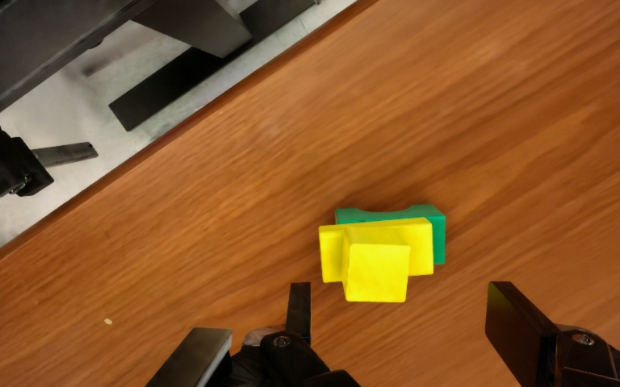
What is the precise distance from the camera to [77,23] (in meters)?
0.24

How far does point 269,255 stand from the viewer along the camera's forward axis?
29.0 cm

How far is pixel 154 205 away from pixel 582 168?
0.876 feet

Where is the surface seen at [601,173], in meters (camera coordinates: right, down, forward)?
(0.181, -0.012, 0.280)

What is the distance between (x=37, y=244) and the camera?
289 millimetres

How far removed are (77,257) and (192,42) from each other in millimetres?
494

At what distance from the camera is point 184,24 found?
0.60 meters

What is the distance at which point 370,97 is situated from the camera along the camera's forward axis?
0.27 meters

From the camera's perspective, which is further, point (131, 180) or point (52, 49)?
point (131, 180)

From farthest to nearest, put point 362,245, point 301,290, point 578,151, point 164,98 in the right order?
point 164,98 → point 578,151 → point 362,245 → point 301,290

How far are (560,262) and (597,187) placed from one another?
5.2cm

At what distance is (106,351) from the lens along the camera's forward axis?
0.996ft

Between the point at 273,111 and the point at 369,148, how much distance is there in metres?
0.06

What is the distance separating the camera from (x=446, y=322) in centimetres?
29.9

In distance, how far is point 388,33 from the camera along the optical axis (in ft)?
0.86

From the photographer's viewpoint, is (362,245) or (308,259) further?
(308,259)

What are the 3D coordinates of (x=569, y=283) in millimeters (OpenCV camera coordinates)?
(169, 59, 294)
